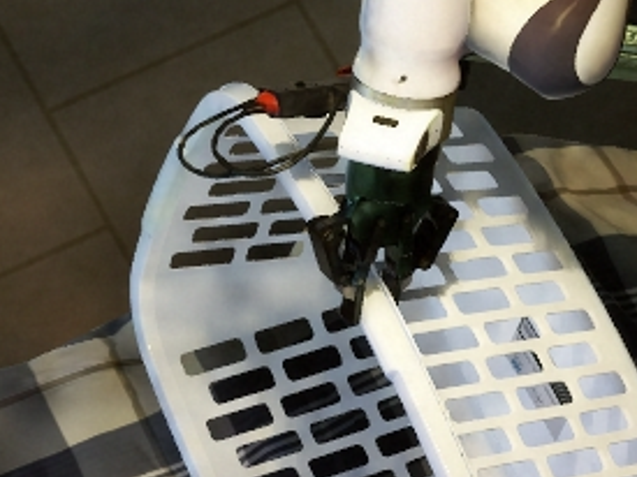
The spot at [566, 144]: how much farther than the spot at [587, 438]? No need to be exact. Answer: roughly 0.7 m
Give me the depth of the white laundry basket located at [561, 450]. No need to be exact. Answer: roughly 4.4 m
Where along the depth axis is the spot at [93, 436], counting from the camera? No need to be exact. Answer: roughly 4.9 m
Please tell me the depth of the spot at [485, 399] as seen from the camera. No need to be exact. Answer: roughly 4.8 m
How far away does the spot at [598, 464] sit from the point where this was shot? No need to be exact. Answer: roughly 4.6 m
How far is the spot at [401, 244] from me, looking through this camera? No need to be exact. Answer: roughly 4.4 m
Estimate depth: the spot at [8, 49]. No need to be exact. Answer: roughly 5.9 m
